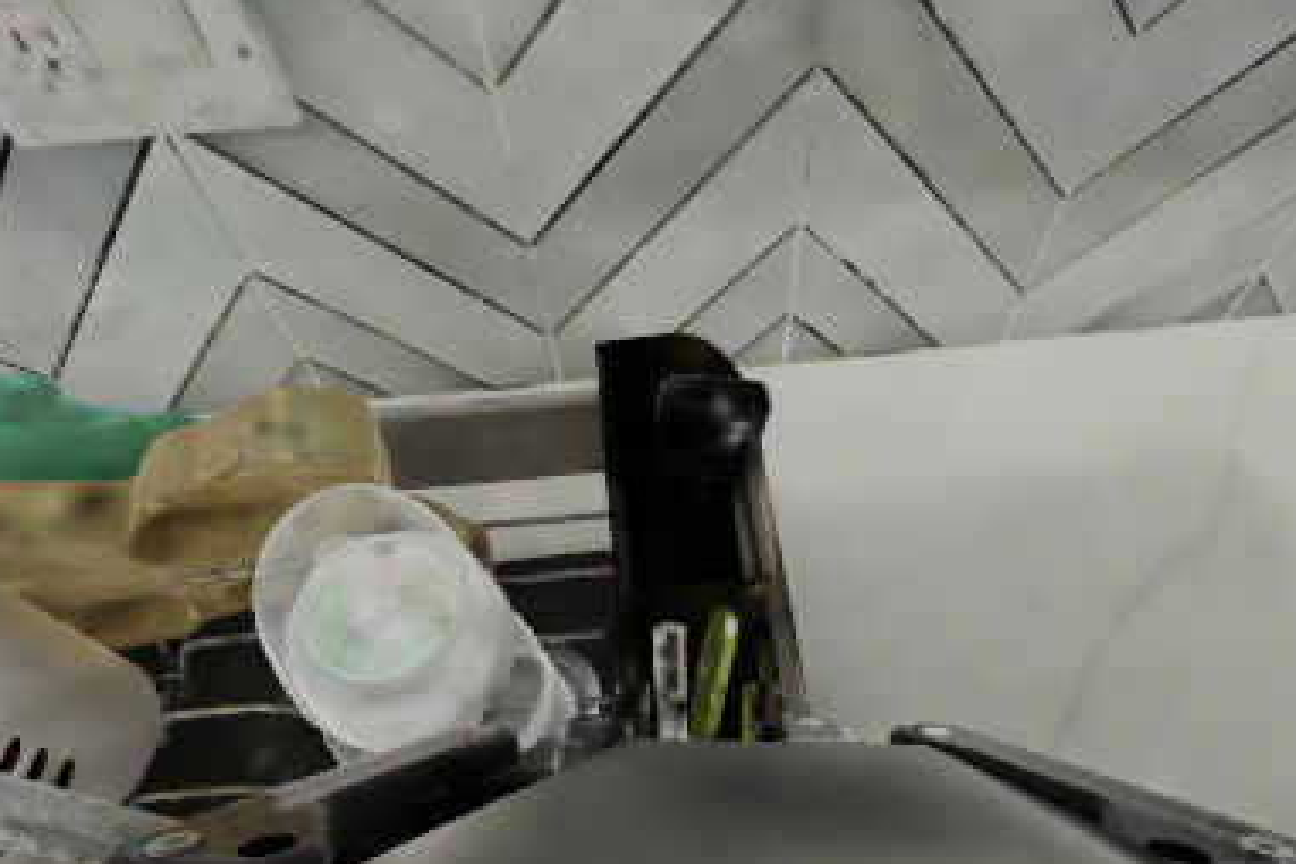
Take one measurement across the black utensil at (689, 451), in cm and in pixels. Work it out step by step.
Physical size ≈ 3.7 cm
Endpoints: (650, 446), (744, 459)
Size in pixels = √((744 - 650)² + (459 - 446)²) = 95 px
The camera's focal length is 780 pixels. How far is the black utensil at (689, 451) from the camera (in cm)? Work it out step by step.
Depth = focal length · physical size / size in pixels = 780 · 3.7 / 95 = 30.4 cm
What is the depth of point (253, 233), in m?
0.400
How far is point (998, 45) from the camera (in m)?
0.354
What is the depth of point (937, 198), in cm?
42.0
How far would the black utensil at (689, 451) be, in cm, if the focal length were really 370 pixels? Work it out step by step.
Depth = focal length · physical size / size in pixels = 370 · 3.7 / 95 = 14.4 cm
